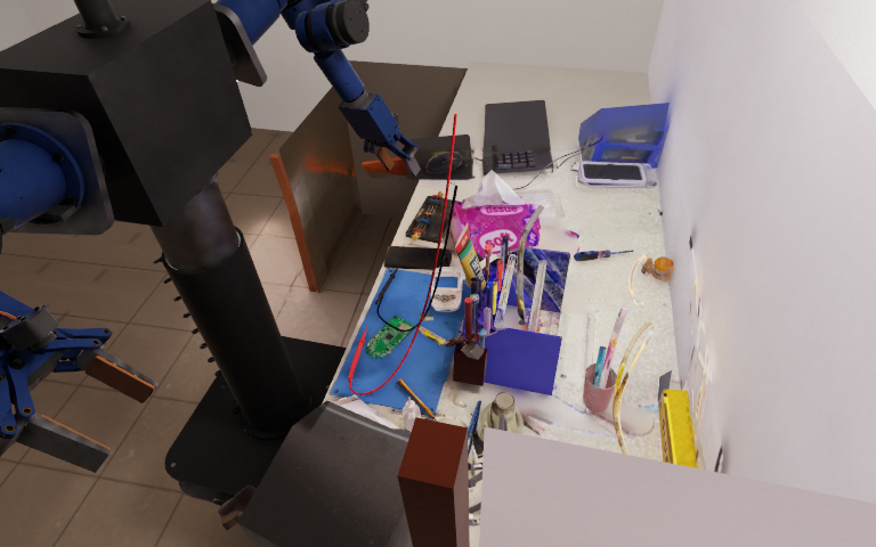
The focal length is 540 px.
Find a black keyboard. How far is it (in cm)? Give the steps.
Position in the image: (522, 124)
Endpoints: (483, 141), (549, 136)
Apparent size = sqrt((549 - 483)^2 + (141 - 136)^2) = 66 px
True size: about 19.7 cm
Depth = focal length * true size / apparent size = 540 * 19.7 / 66 = 161.2 cm
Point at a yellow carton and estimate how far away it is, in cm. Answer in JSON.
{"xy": [672, 424], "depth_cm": 88.6}
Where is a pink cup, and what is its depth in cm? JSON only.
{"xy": [598, 399], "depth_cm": 91.6}
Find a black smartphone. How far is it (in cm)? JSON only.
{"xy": [402, 255], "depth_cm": 125.2}
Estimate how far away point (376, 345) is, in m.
1.07
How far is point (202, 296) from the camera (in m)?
1.06
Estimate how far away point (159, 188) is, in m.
0.81
